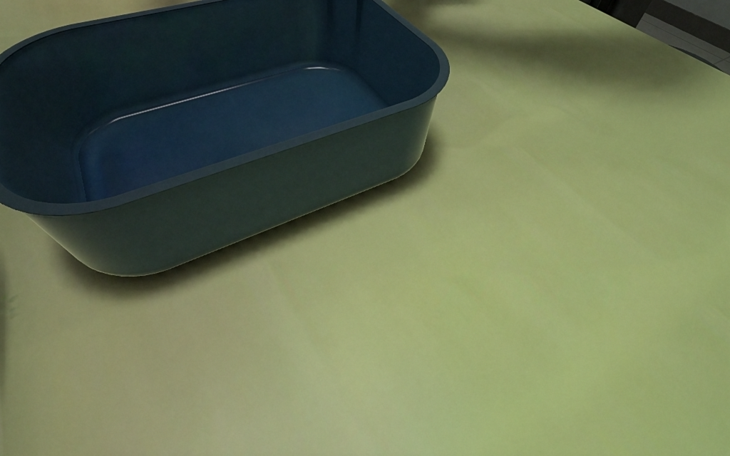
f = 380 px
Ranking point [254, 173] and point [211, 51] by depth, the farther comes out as point [211, 51].
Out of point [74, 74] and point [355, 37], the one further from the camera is point [355, 37].
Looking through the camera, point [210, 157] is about 26.0 centimeters away.
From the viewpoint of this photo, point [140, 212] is 16.7 centimeters away.
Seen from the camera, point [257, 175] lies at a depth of 18.6 centimeters.
